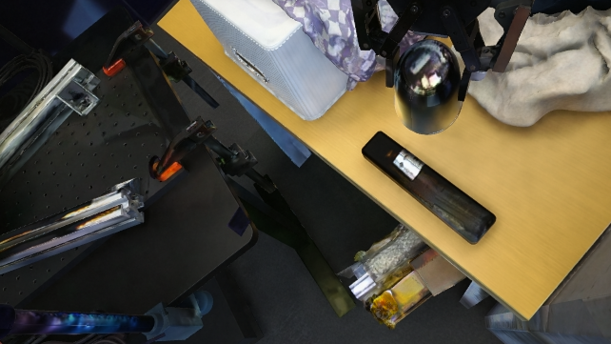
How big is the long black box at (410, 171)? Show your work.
True size ≈ 19.6 cm
Edge pixels: (370, 139), (486, 232)
Size in pixels = √((486 - 370)² + (232 - 139)²) = 149 px
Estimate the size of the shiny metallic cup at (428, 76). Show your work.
True size ≈ 9.3 cm
Edge pixels: (428, 39), (428, 135)
Size in pixels = 135 - 39 = 96 px
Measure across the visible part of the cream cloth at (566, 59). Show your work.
True size ≈ 12.3 cm
Edge pixels: (559, 12), (575, 110)
Size in pixels = √((575 - 559)² + (110 - 12)²) = 99 px
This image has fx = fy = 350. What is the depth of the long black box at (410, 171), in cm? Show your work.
Distance from the camera = focal length × true size / size in pixels = 350 × 19.6 / 149 = 46.0 cm
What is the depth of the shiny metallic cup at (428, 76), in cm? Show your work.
Distance from the camera = focal length × true size / size in pixels = 350 × 9.3 / 96 = 33.9 cm
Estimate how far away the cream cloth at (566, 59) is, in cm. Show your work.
Distance from the camera = focal length × true size / size in pixels = 350 × 12.3 / 99 = 43.5 cm
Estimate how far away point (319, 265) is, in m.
1.225
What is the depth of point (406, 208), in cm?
48.9
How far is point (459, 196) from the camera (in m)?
0.445
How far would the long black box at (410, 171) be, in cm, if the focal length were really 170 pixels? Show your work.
Distance from the camera = focal length × true size / size in pixels = 170 × 19.6 / 149 = 22.4 cm
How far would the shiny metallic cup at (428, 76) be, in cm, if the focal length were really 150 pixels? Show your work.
Distance from the camera = focal length × true size / size in pixels = 150 × 9.3 / 96 = 14.5 cm
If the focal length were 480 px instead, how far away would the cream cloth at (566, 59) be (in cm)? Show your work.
Distance from the camera = focal length × true size / size in pixels = 480 × 12.3 / 99 = 59.6 cm
